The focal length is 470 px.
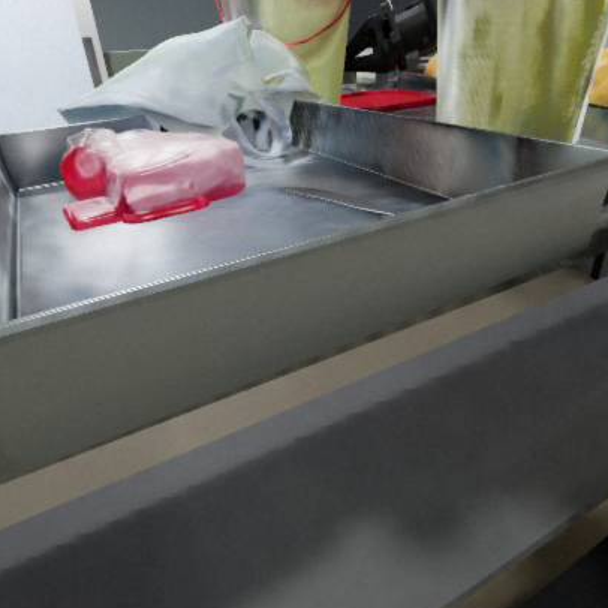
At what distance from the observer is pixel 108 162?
36.8cm

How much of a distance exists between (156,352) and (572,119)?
43.7cm

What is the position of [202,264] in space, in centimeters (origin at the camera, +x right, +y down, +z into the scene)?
(-6.1, -2.4, 28.0)

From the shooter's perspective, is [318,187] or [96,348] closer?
[96,348]

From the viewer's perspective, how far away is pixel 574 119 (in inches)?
16.48

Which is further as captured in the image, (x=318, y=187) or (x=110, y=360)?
(x=318, y=187)

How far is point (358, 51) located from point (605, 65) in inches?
13.66

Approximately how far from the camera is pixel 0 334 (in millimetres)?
129

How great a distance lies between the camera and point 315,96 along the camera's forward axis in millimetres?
526

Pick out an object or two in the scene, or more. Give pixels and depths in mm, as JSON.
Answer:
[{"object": "pink packaged meat", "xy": [141, 175], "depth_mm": 347}, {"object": "steel knife", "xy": [361, 204], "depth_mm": 344}, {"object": "rectangular steel pan", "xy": [35, 366], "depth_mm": 140}, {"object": "white plastic lettuce bag", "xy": [199, 63], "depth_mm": 496}]

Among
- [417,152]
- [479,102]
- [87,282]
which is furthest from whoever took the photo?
[479,102]

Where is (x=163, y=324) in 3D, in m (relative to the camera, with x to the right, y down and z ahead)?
(-0.046, 0.006, 0.154)

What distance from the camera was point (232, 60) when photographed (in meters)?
0.507

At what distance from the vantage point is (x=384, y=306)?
8.00 inches

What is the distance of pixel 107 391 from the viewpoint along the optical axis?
0.156m

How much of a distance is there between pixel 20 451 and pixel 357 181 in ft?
1.073

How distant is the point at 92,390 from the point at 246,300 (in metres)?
0.058

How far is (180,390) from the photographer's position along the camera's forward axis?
0.559 ft
